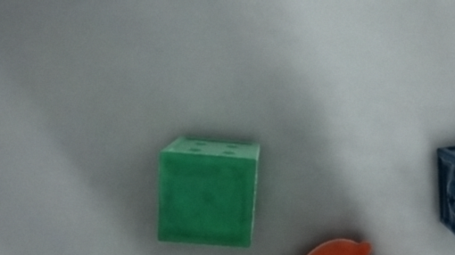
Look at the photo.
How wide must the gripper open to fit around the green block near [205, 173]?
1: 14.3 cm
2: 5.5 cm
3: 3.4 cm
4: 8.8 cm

2

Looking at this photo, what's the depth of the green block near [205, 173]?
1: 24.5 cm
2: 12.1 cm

1

